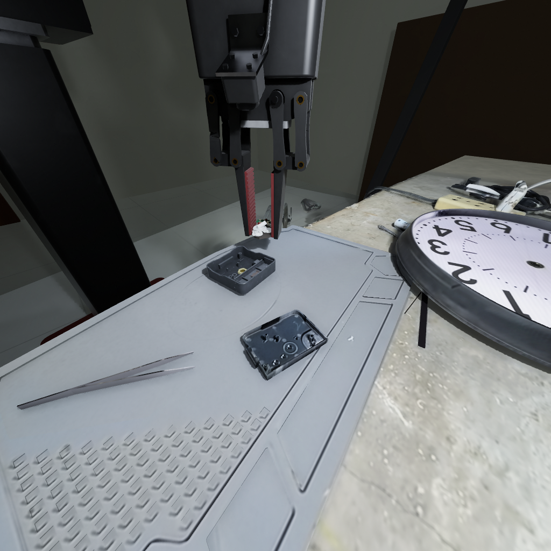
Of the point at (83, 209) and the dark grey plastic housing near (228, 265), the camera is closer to the dark grey plastic housing near (228, 265).
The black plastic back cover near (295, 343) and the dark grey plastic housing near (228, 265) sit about 5.1 in from each other.
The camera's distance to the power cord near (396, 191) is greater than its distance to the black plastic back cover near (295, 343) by 12.1 in.
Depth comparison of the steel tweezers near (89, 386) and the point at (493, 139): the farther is the point at (493, 139).
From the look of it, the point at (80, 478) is 4.6 in from the camera.
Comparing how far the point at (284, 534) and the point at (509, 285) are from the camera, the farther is the point at (509, 285).
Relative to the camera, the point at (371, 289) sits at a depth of 9.3 in.
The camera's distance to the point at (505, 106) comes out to 41.1 in.
